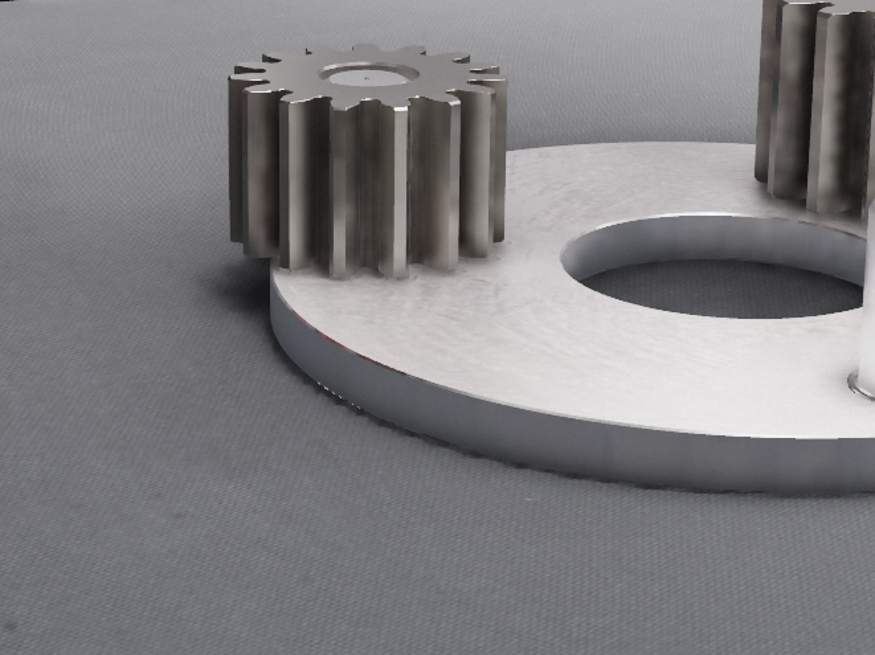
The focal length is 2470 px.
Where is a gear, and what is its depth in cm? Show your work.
Position in the image: (393, 195)
Edges: (229, 160), (505, 160)
Apparent size = 505 - 229 = 276 px
Real size: about 4.2 cm
Distance from the camera = focal length * real size / apparent size = 2470 * 4.2 / 276 = 37.6 cm
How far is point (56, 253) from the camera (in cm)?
39.5
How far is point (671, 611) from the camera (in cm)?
27.3
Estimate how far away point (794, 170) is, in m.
0.398
